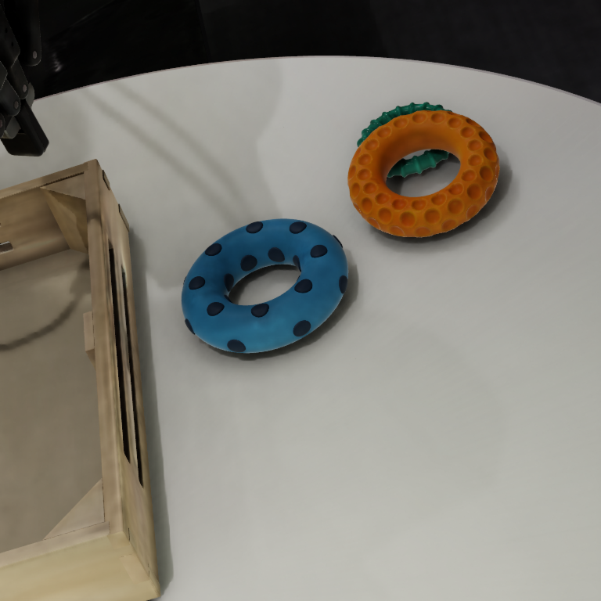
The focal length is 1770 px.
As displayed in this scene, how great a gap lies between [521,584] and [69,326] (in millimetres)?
346

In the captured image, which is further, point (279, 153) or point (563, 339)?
point (279, 153)

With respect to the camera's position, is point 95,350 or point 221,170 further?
point 221,170

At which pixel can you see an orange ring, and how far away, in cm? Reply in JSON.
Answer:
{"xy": [432, 206], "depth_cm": 99.0}

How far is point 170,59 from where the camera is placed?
140.6 cm

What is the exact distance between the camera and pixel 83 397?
0.989m

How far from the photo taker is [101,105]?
47.33 inches

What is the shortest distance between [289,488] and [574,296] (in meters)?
0.185

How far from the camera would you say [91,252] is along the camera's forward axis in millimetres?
996

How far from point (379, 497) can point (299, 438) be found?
0.215 ft

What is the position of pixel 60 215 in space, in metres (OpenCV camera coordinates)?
(-0.145, -0.051, 1.068)

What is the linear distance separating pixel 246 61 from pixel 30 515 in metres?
0.391

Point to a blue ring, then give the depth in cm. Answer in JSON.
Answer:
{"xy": [251, 244], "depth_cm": 101.1}

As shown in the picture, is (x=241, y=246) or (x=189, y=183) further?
(x=189, y=183)

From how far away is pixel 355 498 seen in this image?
2.890ft

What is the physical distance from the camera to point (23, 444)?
38.39 inches

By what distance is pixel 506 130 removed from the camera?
1.058 m

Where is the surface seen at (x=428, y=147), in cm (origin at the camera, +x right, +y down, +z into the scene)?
(7.5, -9.0, 103.8)

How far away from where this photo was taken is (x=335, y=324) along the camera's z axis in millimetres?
978
